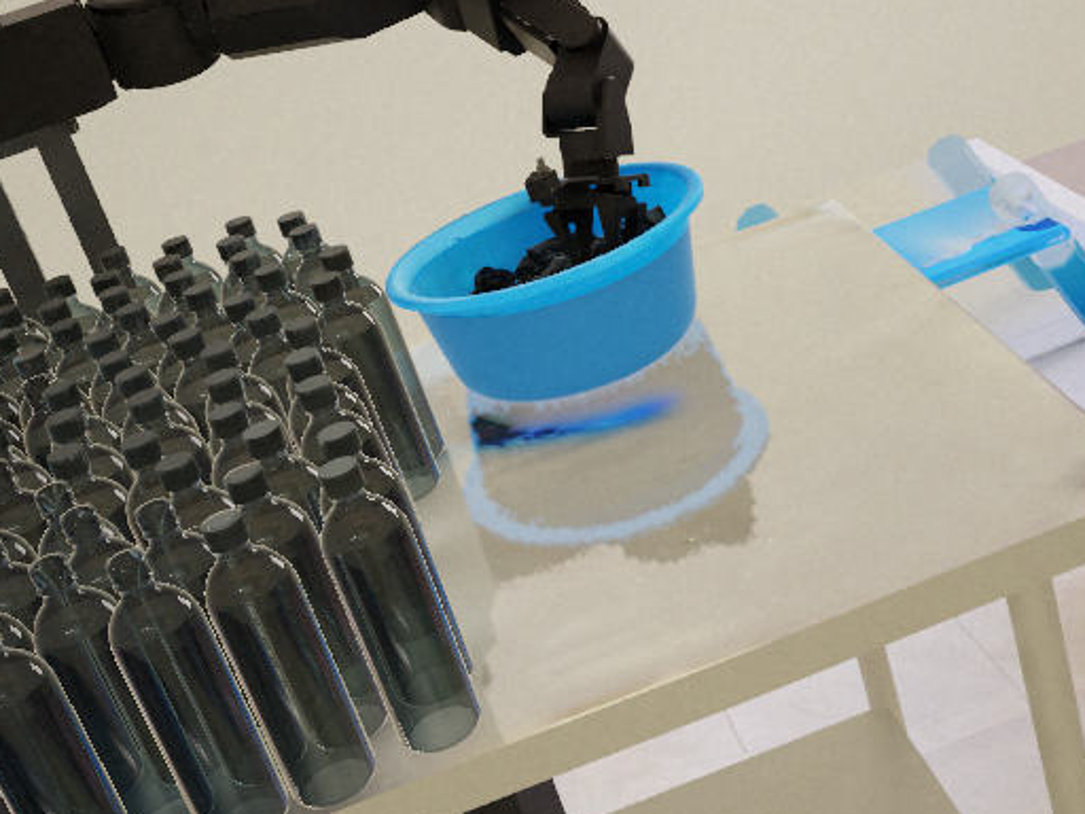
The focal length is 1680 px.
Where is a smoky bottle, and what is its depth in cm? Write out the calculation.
Location: (251, 787)
Opposite edges: (144, 719), (232, 674)
Size in pixels = √((232 − 144)² + (719 − 674)²) = 99 px
True size ≈ 6.2 cm
Distance = focal length × true size / size in pixels = 1680 × 6.2 / 99 = 105.2 cm
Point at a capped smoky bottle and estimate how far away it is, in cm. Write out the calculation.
Location: (357, 567)
Opposite edges: (356, 638), (441, 604)
Size in pixels = √((441 − 356)² + (638 − 604)²) = 92 px
True size ≈ 6.2 cm
Distance = focal length × true size / size in pixels = 1680 × 6.2 / 92 = 113.2 cm
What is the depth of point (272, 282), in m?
1.538
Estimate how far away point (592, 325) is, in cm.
161.5
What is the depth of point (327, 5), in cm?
186.0
